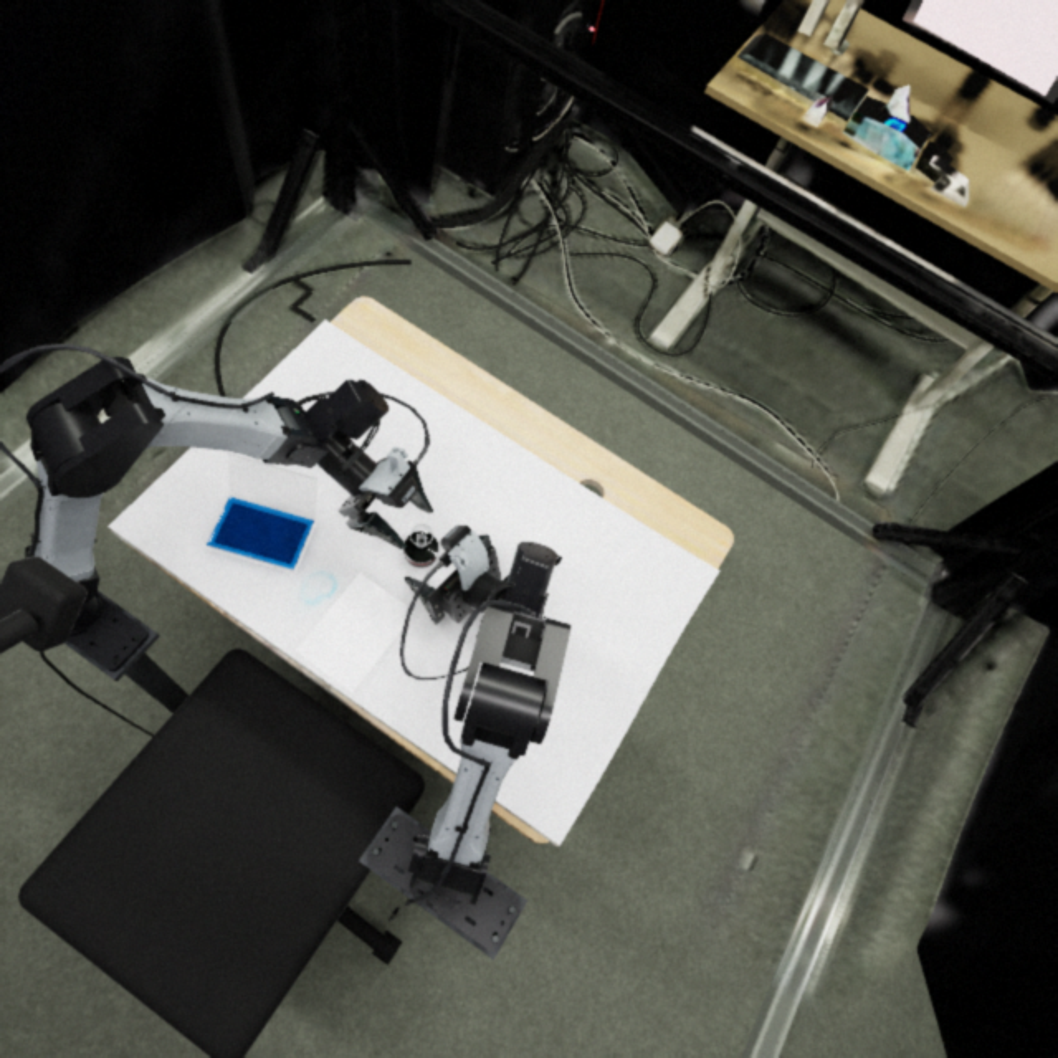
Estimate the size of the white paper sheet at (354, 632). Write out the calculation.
Real size ≈ 14.5 cm
Endpoints: (324, 671), (385, 592)
Size in the image = sqrt((385 - 324)^2 + (671 - 592)^2) = 100 px
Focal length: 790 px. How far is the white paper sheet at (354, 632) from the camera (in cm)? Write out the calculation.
Distance from the camera = focal length * real size / size in the image = 790 * 14.5 / 100 = 114.5 cm
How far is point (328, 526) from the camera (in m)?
1.209
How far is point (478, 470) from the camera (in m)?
1.289
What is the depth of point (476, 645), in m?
0.777
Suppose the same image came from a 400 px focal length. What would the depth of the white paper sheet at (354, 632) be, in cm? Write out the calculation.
Distance from the camera = focal length * real size / size in the image = 400 * 14.5 / 100 = 58.0 cm
